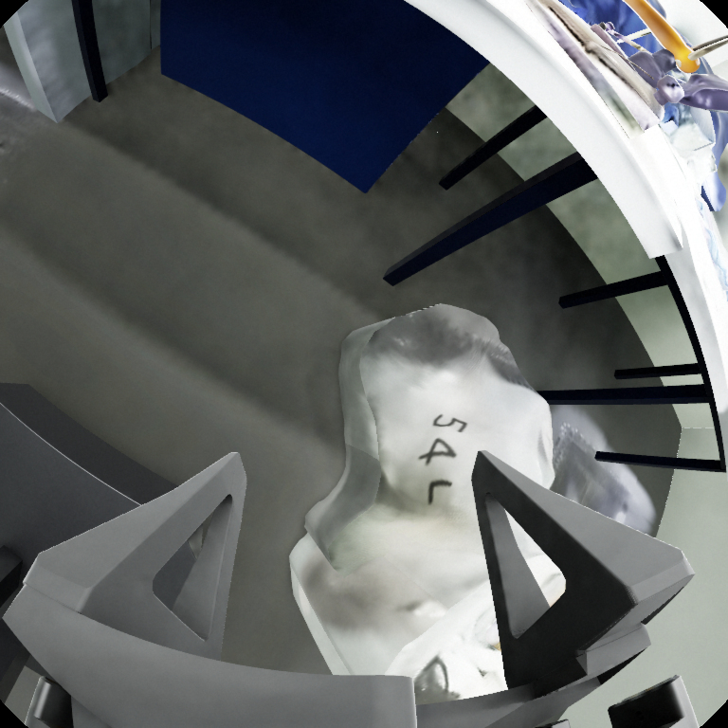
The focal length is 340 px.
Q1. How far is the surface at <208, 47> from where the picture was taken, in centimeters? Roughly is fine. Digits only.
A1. 58

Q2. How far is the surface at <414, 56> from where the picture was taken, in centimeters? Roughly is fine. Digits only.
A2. 48

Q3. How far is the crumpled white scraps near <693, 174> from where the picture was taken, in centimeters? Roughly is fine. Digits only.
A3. 49

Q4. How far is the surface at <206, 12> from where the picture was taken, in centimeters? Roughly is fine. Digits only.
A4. 46

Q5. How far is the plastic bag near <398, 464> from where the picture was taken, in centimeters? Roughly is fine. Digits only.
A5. 69

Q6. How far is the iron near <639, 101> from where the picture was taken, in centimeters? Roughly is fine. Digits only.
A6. 19

